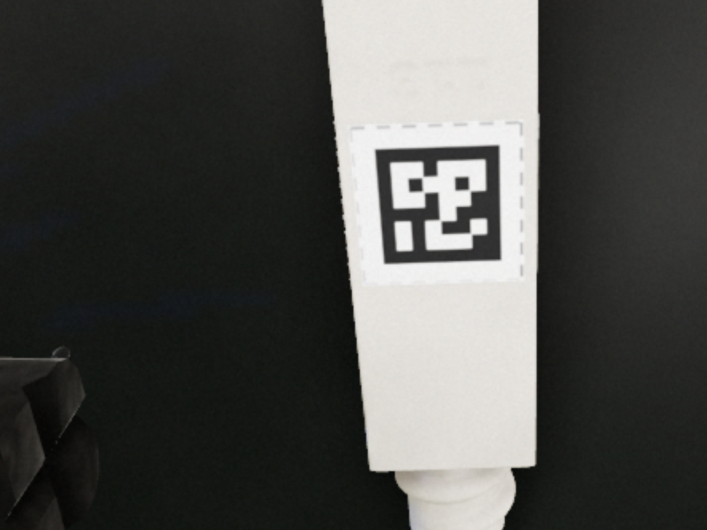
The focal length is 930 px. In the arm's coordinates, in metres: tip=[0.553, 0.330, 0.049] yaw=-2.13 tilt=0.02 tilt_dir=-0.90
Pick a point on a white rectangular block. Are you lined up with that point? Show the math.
White rectangular block: pixel (433, 378)
Spot straight below the gripper: (431, 217)
Gap right in the picture: about 0.000 m
Gap up in the picture: about -0.031 m
Picture right, in the arm's axes = (cos(yaw), sin(yaw)) = (cos(-2.13), sin(-2.13)) = (-0.531, -0.848)
Picture up, in the arm's axes = (-sin(yaw), cos(yaw)) = (0.848, -0.531)
Move = gap right * picture right + gap up * picture up = 0.000 * (-0.531, -0.848) + (-0.031) * (0.848, -0.531) = (-0.026, 0.016) m
Target = tip + move = (0.553, 0.330) + (-0.026, 0.016) = (0.527, 0.346) m
Distance to move = sqrt((-0.026)^2 + 0.016^2) = 0.031 m
Lined up (within 0.02 m)? 0.031 >= 0.02, so no
